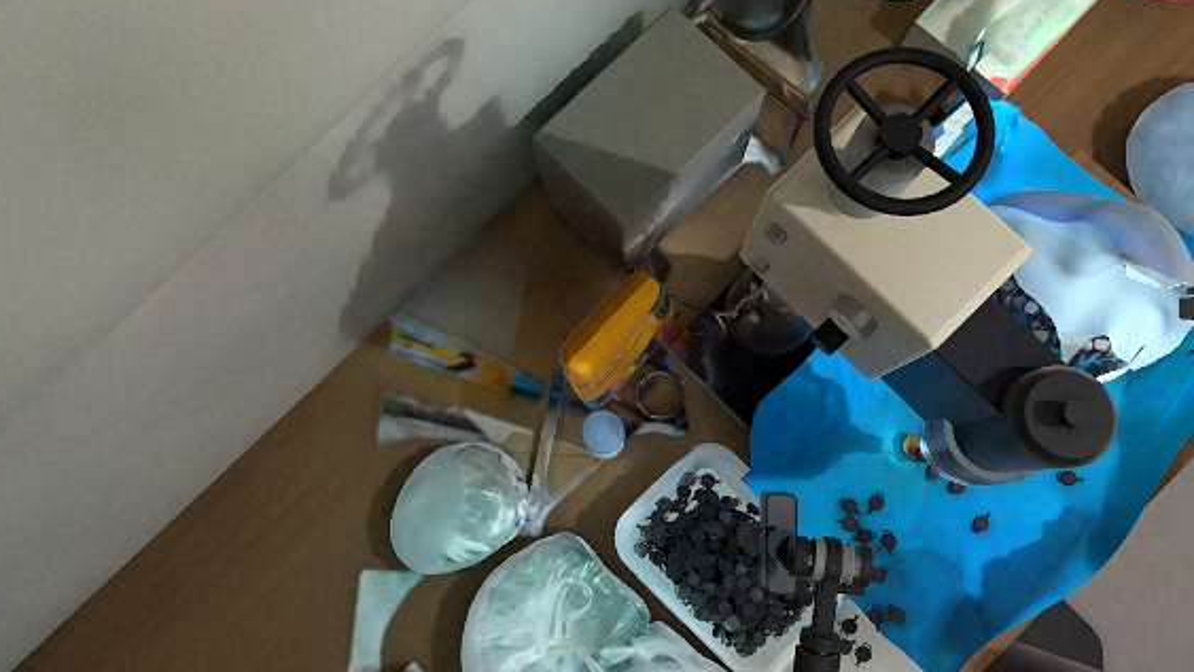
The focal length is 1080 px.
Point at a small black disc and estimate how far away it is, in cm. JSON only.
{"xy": [802, 596], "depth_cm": 175.7}
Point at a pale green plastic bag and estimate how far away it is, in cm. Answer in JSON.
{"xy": [588, 607], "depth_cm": 176.4}
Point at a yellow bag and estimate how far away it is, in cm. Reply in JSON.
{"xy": [597, 361], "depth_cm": 168.8}
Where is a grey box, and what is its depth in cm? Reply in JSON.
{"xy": [628, 174], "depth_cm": 160.6}
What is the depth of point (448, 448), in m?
1.864
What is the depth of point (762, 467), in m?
1.754
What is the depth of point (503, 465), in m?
1.845
